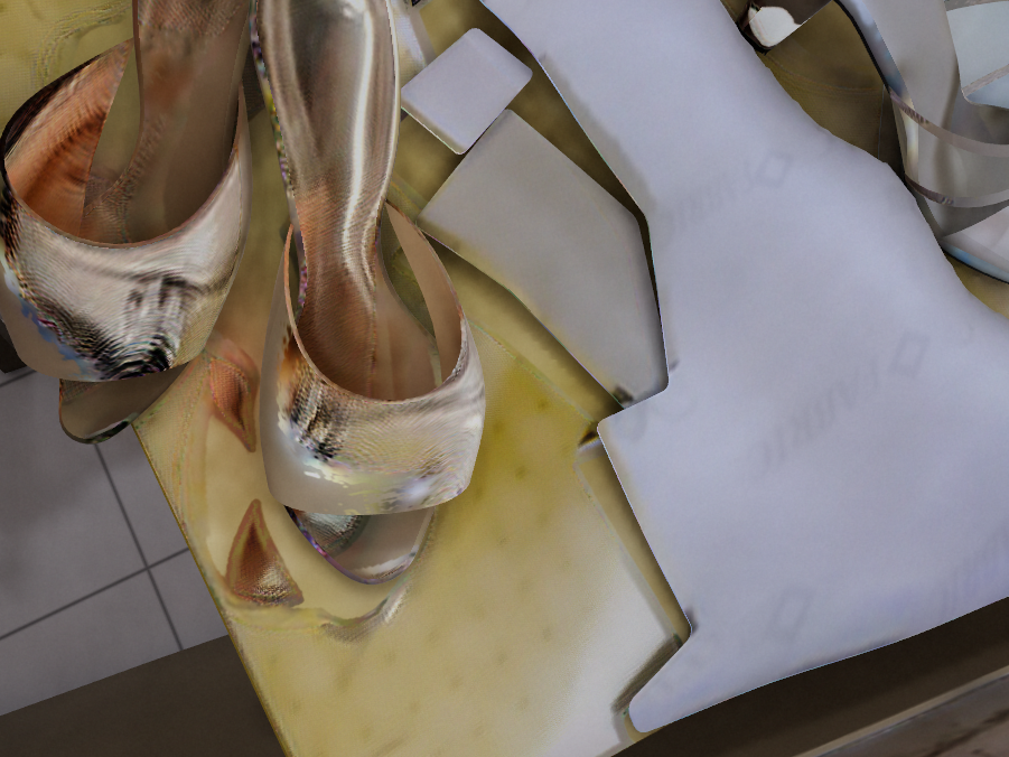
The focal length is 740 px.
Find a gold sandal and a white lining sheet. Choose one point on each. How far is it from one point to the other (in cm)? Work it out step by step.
Gold sandal: at (101, 302), depth: about 30.2 cm
White lining sheet: at (818, 390), depth: about 36.5 cm
Gap in the image plane: about 32.6 cm
Depth gap = 36.5 - 30.2 = 6.3 cm
Distance = sqrt(gap in the image plane^2 + depth gap^2) = sqrt(32.6^2 + 6.3^2) = 33.2 cm
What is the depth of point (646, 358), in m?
0.37
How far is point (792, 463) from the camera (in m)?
0.37
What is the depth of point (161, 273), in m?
0.31
